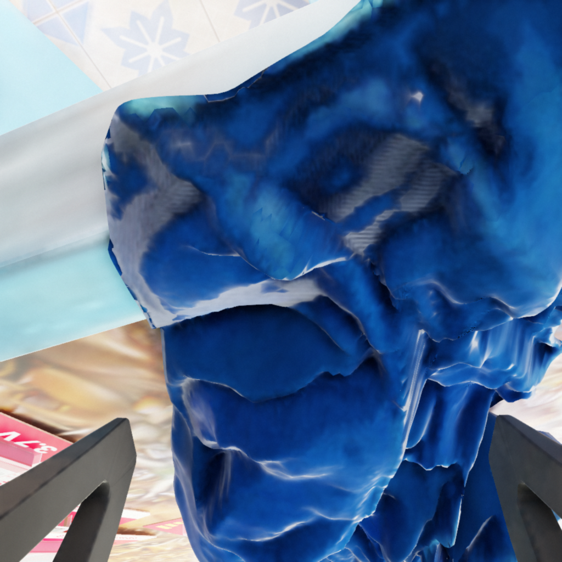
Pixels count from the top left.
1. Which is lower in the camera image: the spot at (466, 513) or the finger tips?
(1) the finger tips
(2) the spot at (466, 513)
(2)
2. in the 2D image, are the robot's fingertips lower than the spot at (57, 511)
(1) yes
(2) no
(2)
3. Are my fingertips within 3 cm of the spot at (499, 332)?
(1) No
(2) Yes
(1)
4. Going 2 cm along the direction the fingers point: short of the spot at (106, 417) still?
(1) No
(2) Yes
(2)
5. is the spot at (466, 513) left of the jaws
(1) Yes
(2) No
(2)
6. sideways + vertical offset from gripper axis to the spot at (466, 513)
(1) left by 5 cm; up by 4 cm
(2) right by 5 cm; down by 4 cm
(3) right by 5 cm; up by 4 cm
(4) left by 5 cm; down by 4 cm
(2)
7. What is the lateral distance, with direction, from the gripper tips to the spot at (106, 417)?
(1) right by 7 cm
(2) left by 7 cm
(2)
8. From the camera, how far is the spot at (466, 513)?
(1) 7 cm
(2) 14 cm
(2)
